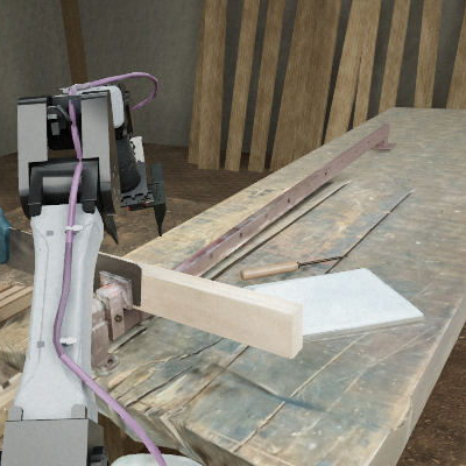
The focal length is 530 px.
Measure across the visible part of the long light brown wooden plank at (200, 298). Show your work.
True size ≈ 6.7 cm
Endpoints: (193, 327), (206, 279)
Apparent size = √((206 − 193)² + (327 − 279)²) = 50 px
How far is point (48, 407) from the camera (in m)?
0.420
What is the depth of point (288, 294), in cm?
89.0
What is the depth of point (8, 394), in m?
1.866
